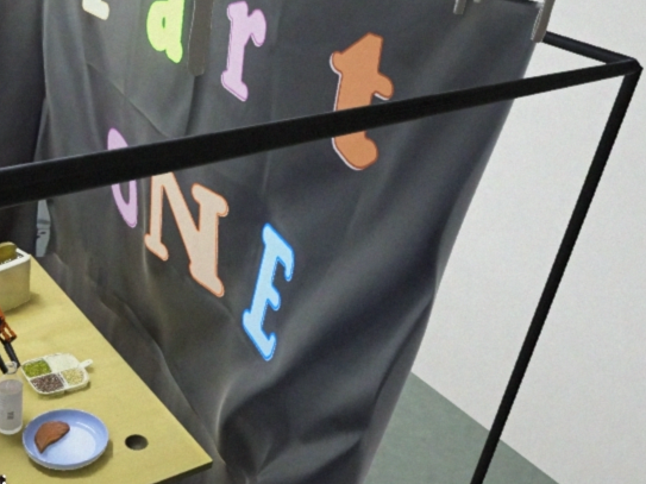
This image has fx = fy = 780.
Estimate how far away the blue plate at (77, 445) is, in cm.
190.5
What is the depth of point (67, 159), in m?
0.457
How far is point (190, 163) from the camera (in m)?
0.524
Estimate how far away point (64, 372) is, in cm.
222.3
